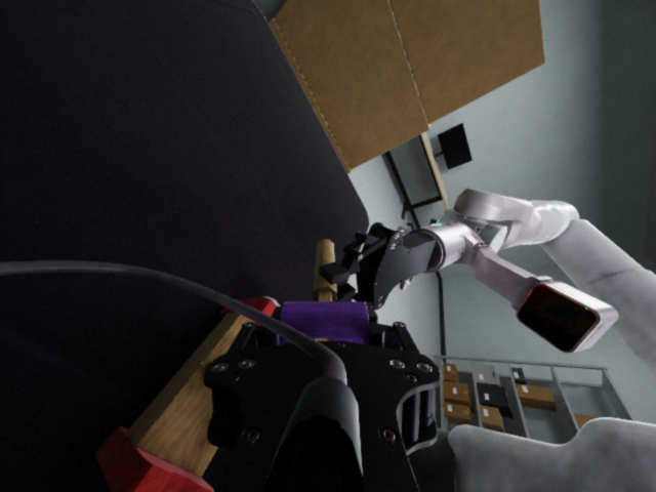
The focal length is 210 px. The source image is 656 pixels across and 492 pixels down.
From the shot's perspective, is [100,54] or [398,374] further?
[100,54]

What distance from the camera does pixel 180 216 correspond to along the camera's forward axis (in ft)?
0.79

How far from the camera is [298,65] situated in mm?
1023

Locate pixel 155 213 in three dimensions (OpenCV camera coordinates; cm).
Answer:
(-18.3, -3.4, 22.2)

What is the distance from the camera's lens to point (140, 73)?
0.793 feet

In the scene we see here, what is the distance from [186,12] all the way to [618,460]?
0.79 metres

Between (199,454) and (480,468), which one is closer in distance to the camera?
(199,454)

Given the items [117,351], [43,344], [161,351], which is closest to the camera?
[43,344]

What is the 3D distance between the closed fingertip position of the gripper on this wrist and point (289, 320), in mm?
32

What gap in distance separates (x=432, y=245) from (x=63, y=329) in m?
0.34

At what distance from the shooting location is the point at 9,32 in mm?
171

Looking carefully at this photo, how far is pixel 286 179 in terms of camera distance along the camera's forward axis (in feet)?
1.31

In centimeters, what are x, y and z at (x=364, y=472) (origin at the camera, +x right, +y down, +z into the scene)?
(0.8, 5.1, 4.7)

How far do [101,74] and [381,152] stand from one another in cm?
109.1

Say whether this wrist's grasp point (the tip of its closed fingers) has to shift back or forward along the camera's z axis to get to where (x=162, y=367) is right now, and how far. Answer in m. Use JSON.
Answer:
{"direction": "forward", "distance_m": 0.048}

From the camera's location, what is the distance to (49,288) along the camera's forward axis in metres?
0.16

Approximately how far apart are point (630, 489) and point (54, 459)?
51.2 centimetres

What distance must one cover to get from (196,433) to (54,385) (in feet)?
0.34

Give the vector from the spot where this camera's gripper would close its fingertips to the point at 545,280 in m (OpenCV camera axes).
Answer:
(0.194, -0.023, 0.034)

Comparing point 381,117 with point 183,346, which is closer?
point 183,346

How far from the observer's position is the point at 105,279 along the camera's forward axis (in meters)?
0.18

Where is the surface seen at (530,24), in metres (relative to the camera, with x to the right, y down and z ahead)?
(0.698, -0.765, 0.721)

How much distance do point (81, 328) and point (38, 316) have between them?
25 mm

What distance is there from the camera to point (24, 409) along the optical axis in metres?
0.14

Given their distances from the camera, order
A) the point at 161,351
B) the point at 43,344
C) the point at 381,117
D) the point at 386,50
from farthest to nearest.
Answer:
the point at 381,117 > the point at 386,50 > the point at 161,351 > the point at 43,344

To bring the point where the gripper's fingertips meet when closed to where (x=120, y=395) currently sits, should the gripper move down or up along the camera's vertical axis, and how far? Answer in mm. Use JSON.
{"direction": "down", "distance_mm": 70}

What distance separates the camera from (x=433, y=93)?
3.010 feet
